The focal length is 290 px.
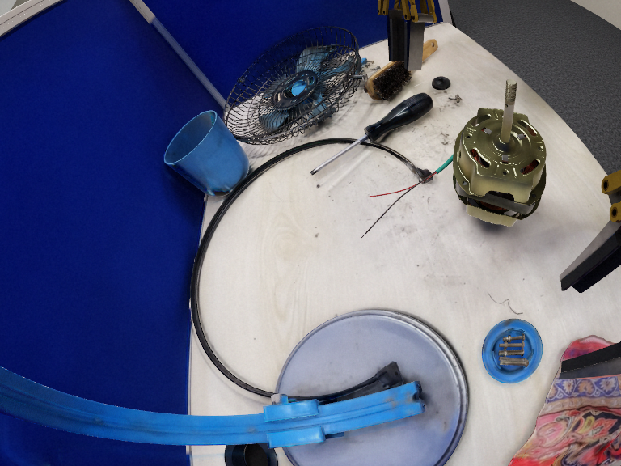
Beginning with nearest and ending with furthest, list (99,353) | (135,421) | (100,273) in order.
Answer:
(135,421) < (99,353) < (100,273)

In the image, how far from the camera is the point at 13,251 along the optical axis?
0.18m

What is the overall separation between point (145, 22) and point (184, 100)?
0.688 feet

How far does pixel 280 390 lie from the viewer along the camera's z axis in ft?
0.90

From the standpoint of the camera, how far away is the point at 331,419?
204 mm

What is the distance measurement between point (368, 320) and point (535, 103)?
397mm

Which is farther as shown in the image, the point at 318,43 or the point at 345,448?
the point at 318,43

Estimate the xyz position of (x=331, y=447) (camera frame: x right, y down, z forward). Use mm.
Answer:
(20, 197, 220)

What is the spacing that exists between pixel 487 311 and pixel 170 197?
46.0cm

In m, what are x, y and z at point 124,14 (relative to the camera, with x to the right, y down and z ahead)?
(-0.361, -0.426, 0.379)

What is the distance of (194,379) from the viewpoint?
341mm

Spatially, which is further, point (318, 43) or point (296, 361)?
point (318, 43)

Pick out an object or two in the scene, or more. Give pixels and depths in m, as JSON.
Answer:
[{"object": "wooden brush", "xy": [386, 85], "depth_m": 0.429}, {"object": "black handled screwdriver", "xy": [399, 117], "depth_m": 0.381}, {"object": "blue round cap", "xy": [509, 374], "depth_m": 0.201}, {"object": "blue cup", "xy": [196, 155], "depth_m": 0.399}, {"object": "fan stand", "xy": [416, 405], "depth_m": 0.186}, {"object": "black curved strip", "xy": [266, 394], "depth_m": 0.265}]

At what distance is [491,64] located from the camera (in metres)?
0.39

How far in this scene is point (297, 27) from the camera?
52.5 centimetres

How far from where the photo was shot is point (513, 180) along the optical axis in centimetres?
18.9

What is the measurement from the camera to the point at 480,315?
0.795 feet

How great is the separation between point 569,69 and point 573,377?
6.718 ft
